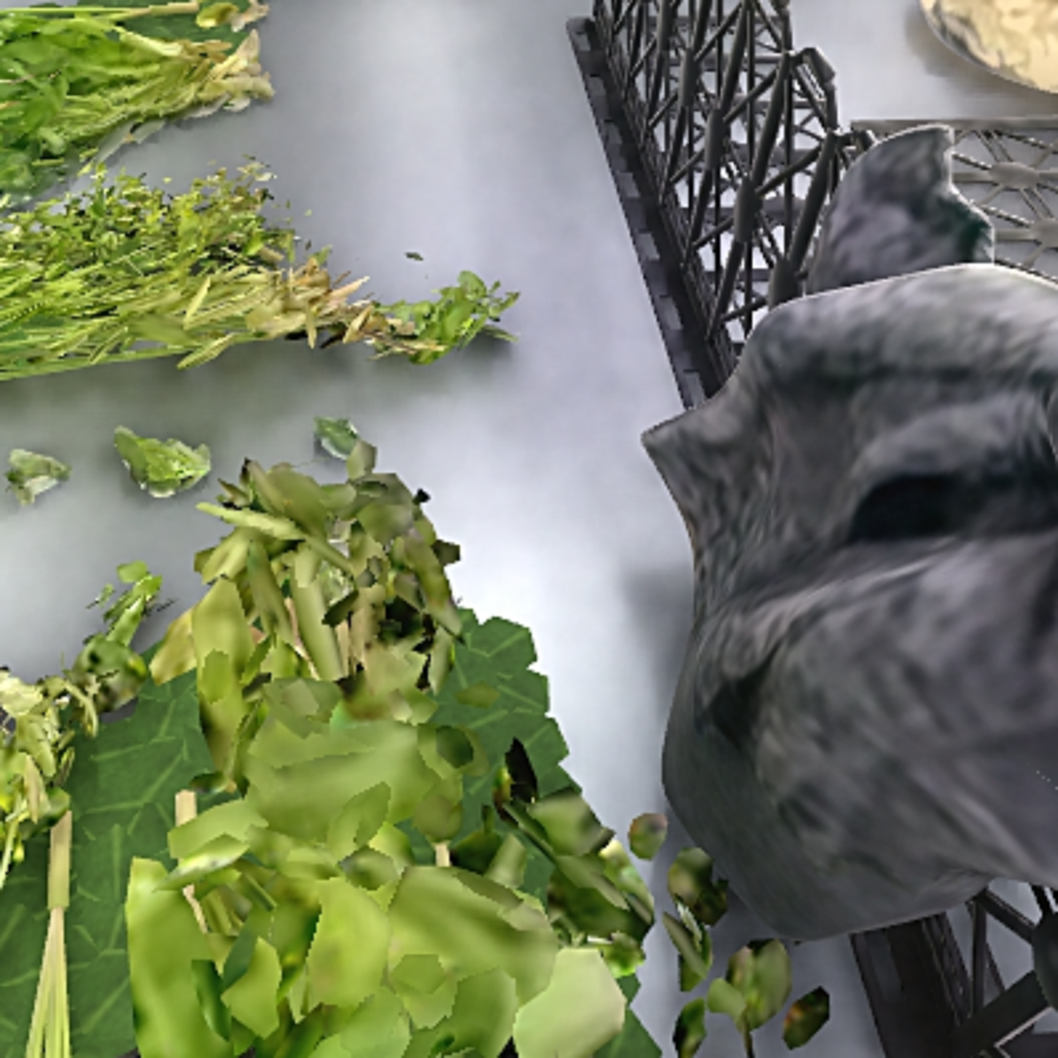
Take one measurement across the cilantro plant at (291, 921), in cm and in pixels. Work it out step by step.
True size: about 5.6 cm
Edge pixels: (130, 960), (523, 867)
Apparent size = sqrt((523 - 130)^2 + (960 - 867)^2) = 404 px
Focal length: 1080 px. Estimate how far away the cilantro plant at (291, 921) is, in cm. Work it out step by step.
Depth = focal length * true size / apparent size = 1080 * 5.6 / 404 = 15.0 cm
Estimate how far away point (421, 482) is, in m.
0.361
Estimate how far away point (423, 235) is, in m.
0.451
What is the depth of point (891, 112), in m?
0.515
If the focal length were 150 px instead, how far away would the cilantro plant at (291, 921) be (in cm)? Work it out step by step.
Depth = focal length * true size / apparent size = 150 * 5.6 / 404 = 2.1 cm
